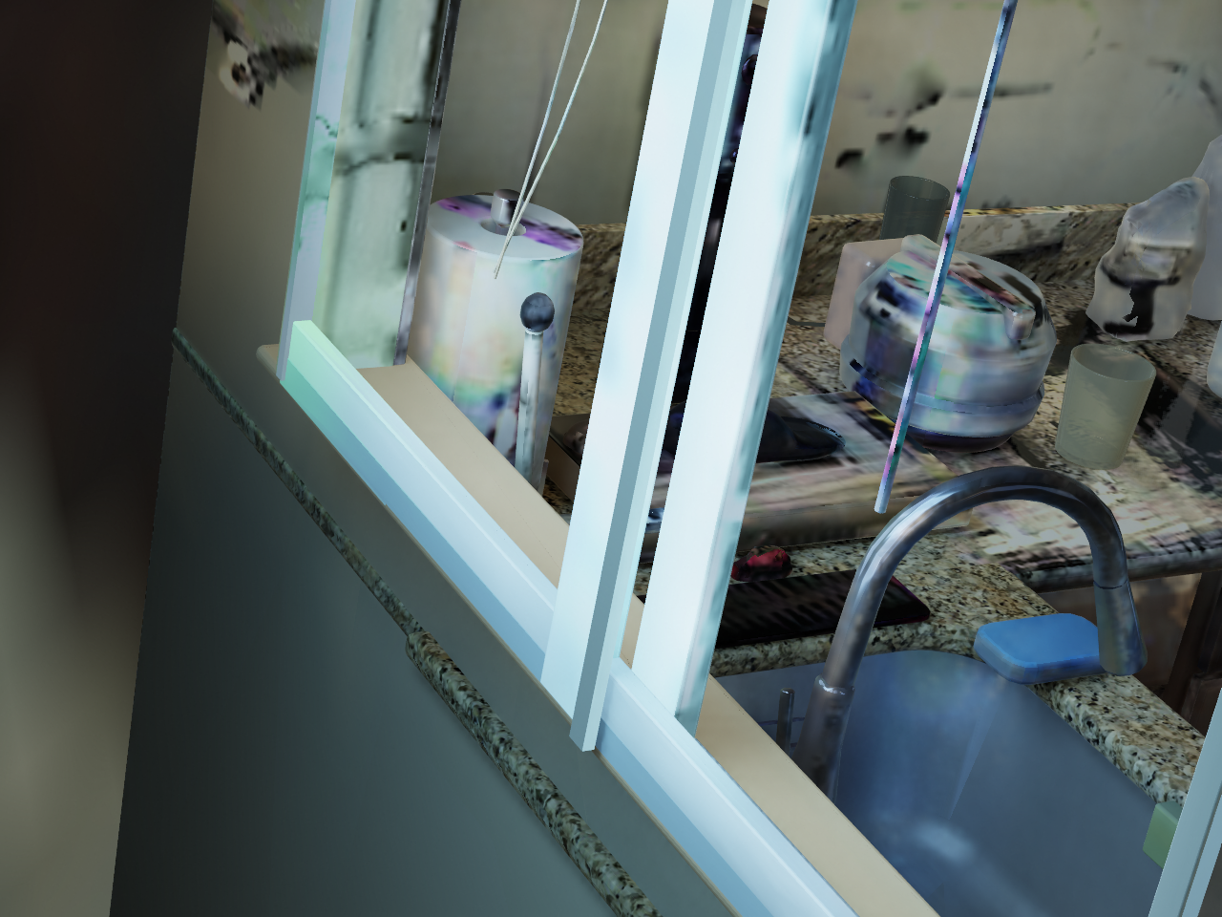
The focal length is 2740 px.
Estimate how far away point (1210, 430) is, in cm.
315.2
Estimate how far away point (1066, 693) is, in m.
2.55
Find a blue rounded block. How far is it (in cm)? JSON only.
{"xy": [1048, 650], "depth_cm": 256.3}
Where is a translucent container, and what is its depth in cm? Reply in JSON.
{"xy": [1106, 415], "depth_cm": 296.4}
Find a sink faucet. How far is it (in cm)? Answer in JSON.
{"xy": [823, 704], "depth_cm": 204.7}
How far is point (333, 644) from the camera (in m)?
2.63
